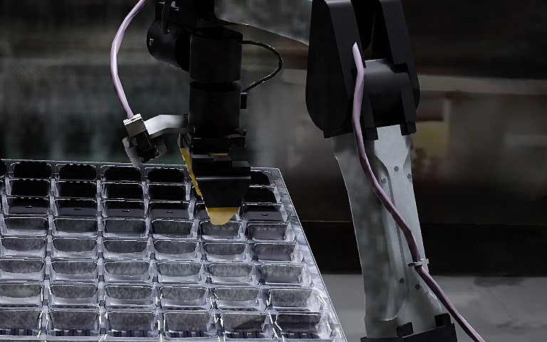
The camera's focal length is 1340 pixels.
**Between pixel (338, 105) and pixel (262, 180), what's closest to the camera?**
pixel (338, 105)

**Between pixel (333, 76) and the black block at (134, 175), what's closest to the camera?**
pixel (333, 76)

**Between pixel (87, 17) and pixel (301, 3), what's closest to the camera?**
pixel (301, 3)

**Between the dark square block at (158, 209) and pixel (209, 162), what's closest to the camera?**
pixel (209, 162)

**Estimate how far the black block at (134, 175) lies from pixel (333, 76) in the physical scene. Use cm.**
62 cm

**Let me know whether pixel (502, 92) is farther from the camera than 400 cm.**
no

